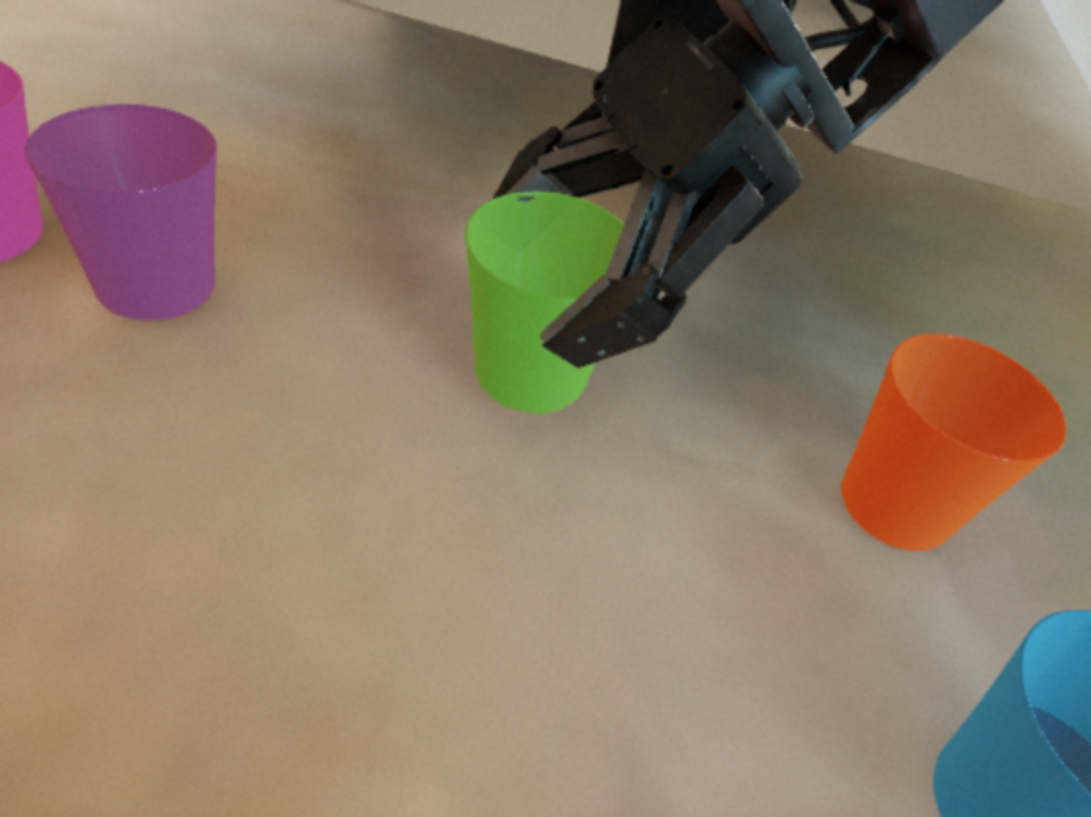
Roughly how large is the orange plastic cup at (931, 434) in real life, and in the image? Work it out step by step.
Physical span ≈ 10.4 cm
Endpoints: (845, 504), (1020, 364)
Span in the image = sqrt((1020 - 845)^2 + (504 - 364)^2) = 224 px
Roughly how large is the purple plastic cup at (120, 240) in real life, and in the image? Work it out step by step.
Physical span ≈ 10.3 cm
Endpoints: (120, 104), (120, 314)
Span in the image = 314 - 104 = 210 px
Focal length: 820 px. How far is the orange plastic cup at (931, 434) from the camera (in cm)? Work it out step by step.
Depth = focal length * physical span / span in the image = 820 * 10.4 / 224 = 38.1 cm
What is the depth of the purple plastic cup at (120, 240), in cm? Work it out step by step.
Depth = focal length * physical span / span in the image = 820 * 10.3 / 210 = 40.2 cm
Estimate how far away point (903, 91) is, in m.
0.347
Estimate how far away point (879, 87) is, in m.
0.353
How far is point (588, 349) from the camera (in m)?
0.345
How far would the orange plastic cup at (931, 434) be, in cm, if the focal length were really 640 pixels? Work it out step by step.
Depth = focal length * physical span / span in the image = 640 * 10.4 / 224 = 29.7 cm
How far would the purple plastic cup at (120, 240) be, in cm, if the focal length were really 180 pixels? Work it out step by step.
Depth = focal length * physical span / span in the image = 180 * 10.3 / 210 = 8.8 cm
